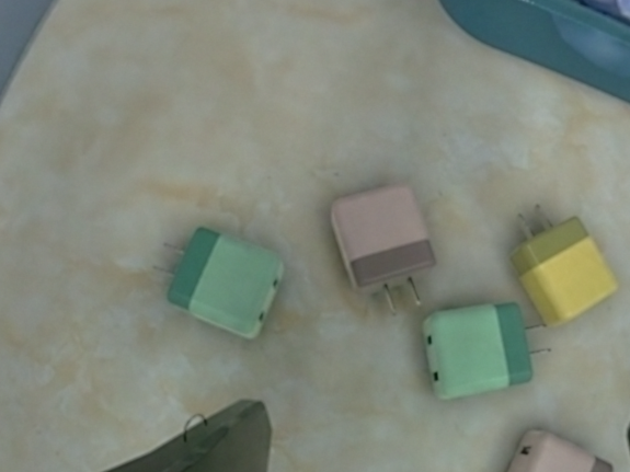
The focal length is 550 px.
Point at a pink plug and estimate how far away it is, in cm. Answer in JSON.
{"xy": [389, 256], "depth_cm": 25.8}
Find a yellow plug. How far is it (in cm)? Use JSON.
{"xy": [560, 257], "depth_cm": 27.0}
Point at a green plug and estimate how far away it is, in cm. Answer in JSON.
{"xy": [484, 343], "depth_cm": 25.6}
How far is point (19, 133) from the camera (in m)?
0.27
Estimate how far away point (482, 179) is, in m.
0.30
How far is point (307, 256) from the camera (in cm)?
28.0
